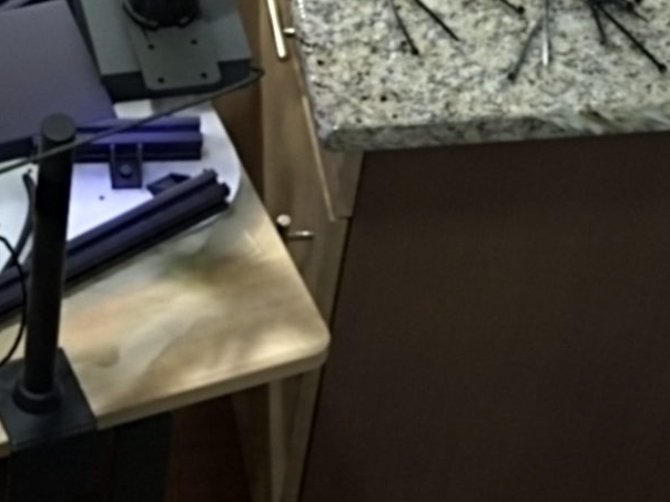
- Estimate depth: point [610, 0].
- 4.22 m
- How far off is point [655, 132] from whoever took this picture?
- 4.21 m
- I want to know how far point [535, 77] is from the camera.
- 4.15 m
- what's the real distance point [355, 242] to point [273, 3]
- 0.24 m
